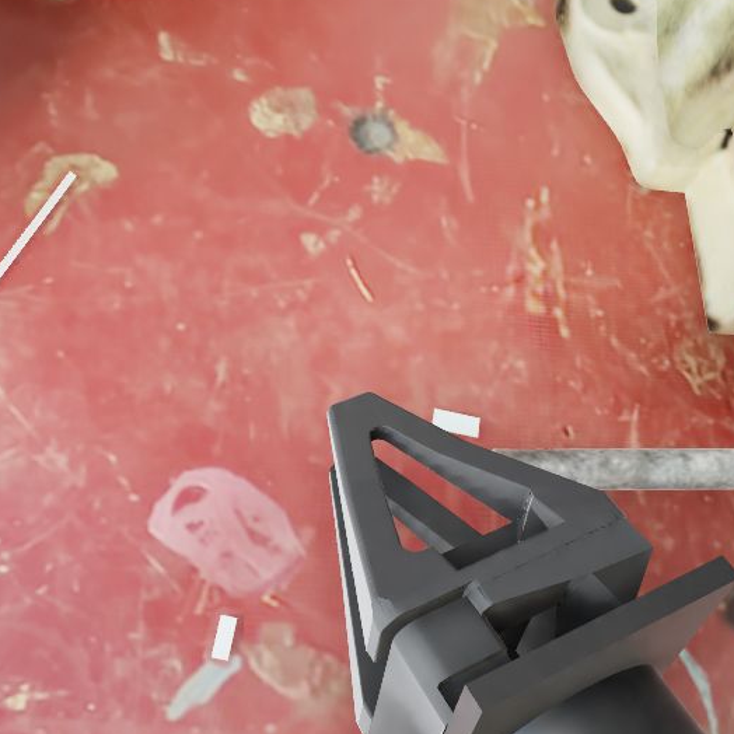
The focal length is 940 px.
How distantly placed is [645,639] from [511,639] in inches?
2.64

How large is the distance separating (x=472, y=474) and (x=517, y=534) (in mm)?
22

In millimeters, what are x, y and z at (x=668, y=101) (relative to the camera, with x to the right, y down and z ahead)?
(114, -100, 370)

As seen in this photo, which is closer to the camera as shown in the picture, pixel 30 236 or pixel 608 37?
pixel 30 236

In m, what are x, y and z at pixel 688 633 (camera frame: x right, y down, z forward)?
(0.072, 0.060, 0.215)

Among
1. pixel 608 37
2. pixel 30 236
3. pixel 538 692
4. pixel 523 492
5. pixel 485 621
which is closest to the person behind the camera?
pixel 538 692

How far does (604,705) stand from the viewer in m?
0.201

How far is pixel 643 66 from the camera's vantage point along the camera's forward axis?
37.7 cm

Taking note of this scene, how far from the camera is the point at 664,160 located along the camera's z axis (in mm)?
367

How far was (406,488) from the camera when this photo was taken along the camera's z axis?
11.27 inches

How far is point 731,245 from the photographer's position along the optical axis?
34.9 centimetres

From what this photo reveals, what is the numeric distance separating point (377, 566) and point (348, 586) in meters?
0.054

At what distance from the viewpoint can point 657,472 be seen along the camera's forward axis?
0.281m

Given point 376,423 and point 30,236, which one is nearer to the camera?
point 376,423

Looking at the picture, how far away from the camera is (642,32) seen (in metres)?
0.381

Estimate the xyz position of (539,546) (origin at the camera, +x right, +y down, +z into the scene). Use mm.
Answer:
(39, 41, 215)

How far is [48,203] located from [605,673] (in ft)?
0.744

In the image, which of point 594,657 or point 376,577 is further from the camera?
point 376,577

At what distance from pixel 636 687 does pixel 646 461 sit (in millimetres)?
89

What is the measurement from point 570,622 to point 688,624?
1.29 inches

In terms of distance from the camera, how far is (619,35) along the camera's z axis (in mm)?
380

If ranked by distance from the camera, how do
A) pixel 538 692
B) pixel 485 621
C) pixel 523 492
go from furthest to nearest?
pixel 523 492
pixel 485 621
pixel 538 692

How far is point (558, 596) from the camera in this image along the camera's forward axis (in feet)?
0.734
